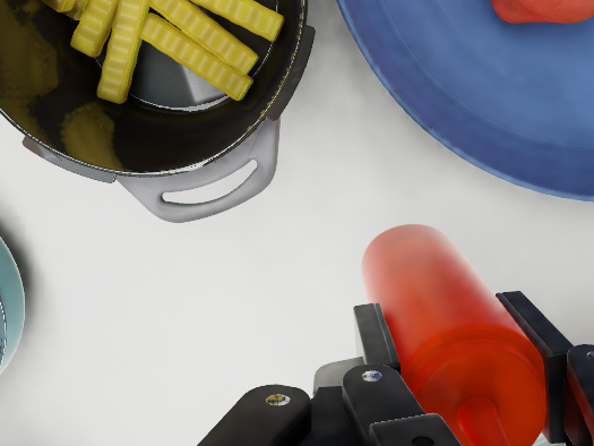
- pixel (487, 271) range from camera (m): 0.302
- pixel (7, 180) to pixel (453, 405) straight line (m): 0.242
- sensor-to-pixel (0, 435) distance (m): 0.331
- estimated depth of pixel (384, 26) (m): 0.258
